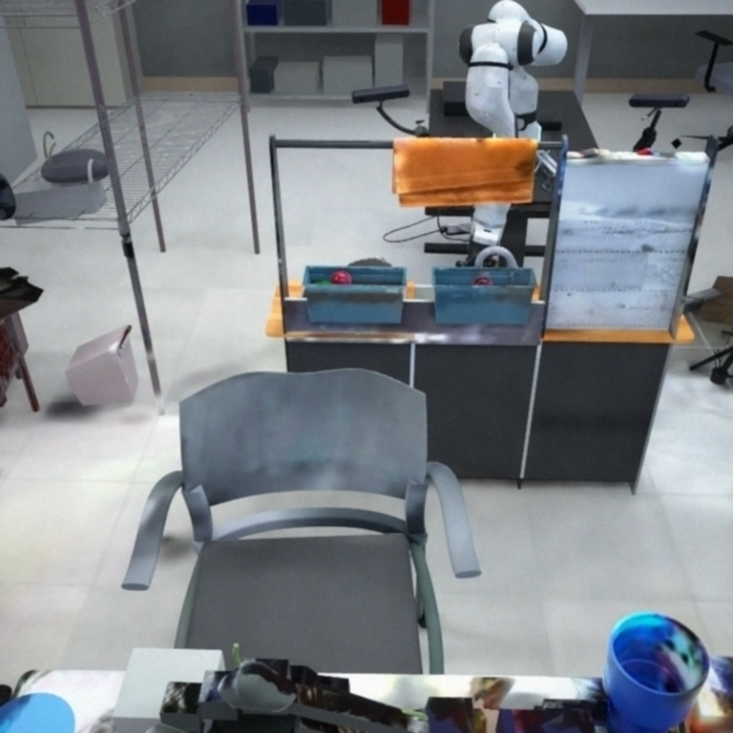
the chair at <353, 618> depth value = 1.57 metres
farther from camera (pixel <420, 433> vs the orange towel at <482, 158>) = the orange towel at <482, 158>
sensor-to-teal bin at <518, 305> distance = 2.04 metres
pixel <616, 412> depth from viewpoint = 2.27 metres
